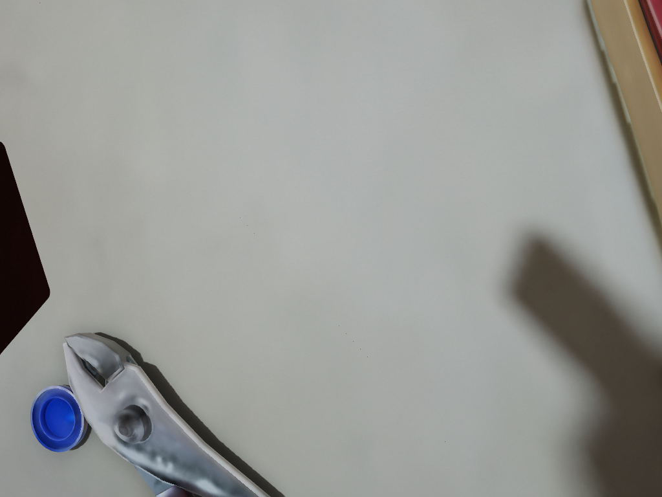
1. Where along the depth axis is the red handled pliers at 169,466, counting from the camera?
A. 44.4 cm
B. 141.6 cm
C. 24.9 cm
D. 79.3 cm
C.
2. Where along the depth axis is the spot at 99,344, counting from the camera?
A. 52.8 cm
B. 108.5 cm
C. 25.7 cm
C.
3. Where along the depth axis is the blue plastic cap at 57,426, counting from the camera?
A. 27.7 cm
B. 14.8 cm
A.
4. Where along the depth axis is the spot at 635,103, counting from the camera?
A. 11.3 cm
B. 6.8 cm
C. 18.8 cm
C.
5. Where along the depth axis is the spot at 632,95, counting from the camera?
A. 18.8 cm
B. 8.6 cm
A.
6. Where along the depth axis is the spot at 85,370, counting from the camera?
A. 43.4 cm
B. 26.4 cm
B.
